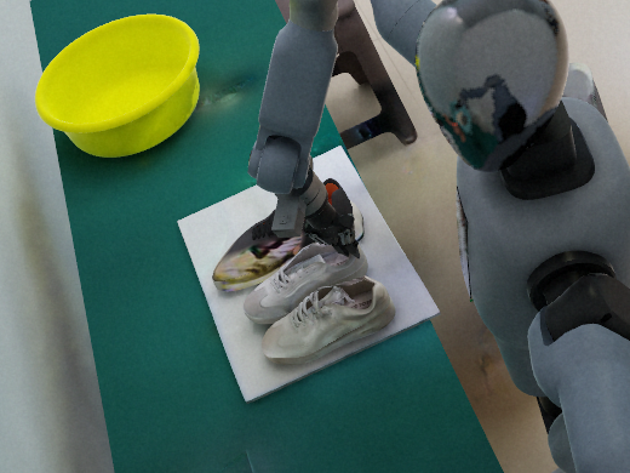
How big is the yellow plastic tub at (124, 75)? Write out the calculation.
Physical size ≈ 37.1 cm
Edges: (48, 125), (198, 50)
Size in the image = sqrt((198 - 48)^2 + (125 - 50)^2) = 168 px
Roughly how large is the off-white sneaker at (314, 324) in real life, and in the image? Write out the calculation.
Physical size ≈ 24.3 cm
Edges: (261, 349), (387, 291)
Size in the image = sqrt((387 - 261)^2 + (349 - 291)^2) = 139 px
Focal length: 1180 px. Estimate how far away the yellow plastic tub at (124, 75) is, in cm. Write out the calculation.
Distance = focal length * physical size / size in the image = 1180 * 37.1 / 168 = 260.6 cm
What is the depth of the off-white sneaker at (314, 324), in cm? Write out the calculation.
Distance = focal length * physical size / size in the image = 1180 * 24.3 / 139 = 206.3 cm
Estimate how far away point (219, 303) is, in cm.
223.4
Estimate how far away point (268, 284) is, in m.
2.143
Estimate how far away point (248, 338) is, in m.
2.148
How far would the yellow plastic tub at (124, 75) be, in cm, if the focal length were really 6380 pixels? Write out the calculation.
Distance = focal length * physical size / size in the image = 6380 * 37.1 / 168 = 1408.9 cm
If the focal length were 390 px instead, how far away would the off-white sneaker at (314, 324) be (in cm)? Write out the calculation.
Distance = focal length * physical size / size in the image = 390 * 24.3 / 139 = 68.2 cm
